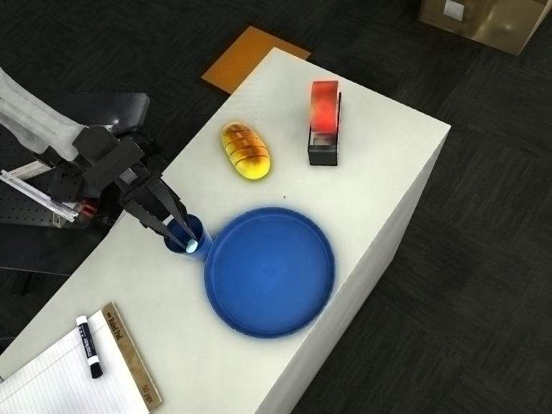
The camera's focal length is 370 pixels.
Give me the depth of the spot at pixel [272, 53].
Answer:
The depth is 0.91m.
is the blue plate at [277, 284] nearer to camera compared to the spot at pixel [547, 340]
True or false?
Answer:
true
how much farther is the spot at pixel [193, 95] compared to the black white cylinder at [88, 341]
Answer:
That's about 1.62m.
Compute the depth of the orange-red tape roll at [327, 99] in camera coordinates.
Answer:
Close to 0.69m.
